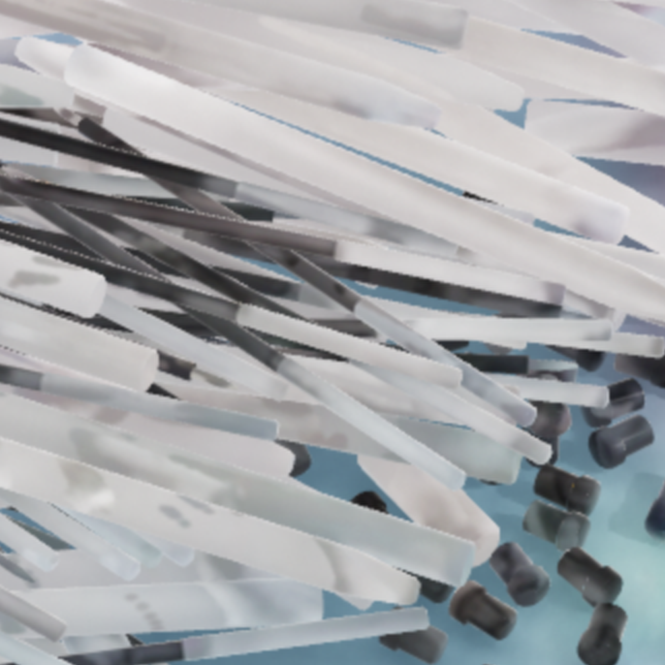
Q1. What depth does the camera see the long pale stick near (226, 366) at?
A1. 86.8 centimetres

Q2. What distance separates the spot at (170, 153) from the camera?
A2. 91.8 centimetres

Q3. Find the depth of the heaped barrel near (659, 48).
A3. 93.4 centimetres

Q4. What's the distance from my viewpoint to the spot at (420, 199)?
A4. 88.9 centimetres

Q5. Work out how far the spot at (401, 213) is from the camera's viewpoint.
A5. 89.0 centimetres

